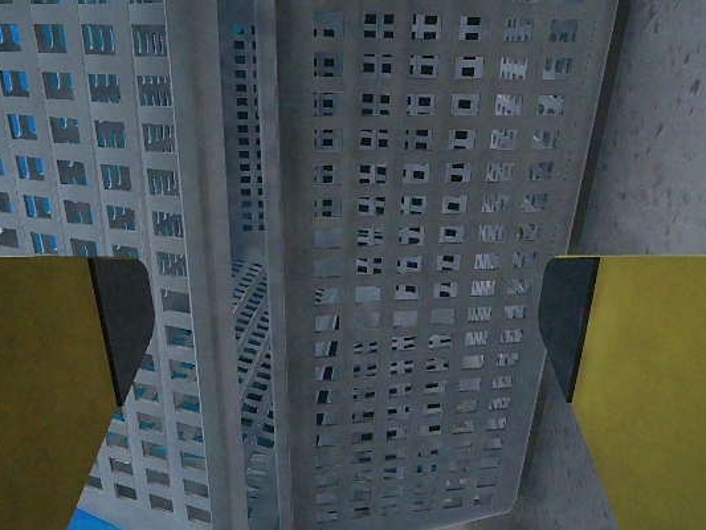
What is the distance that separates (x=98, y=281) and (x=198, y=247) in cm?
3.8

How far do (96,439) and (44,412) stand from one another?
14mm

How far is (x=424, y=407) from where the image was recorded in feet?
1.074

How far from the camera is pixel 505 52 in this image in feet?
0.498

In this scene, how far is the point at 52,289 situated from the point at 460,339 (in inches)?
5.94

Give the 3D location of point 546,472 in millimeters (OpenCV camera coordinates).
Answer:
(80, 86, 214)

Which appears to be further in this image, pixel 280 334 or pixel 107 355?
pixel 280 334

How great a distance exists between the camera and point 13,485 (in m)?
0.057

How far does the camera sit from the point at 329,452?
0.203 m

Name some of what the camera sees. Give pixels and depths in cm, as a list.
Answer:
- white basket (302, 485): 20.8 cm

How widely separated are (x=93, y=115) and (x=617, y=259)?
11.8cm

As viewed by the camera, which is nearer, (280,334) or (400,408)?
(280,334)

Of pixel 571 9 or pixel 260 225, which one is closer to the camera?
pixel 571 9

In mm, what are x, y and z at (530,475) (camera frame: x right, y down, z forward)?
(81, 96, 235)

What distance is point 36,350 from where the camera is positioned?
6.1 cm

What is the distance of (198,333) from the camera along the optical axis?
4.60 inches

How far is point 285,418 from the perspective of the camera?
17.8 cm

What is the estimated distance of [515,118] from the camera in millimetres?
160
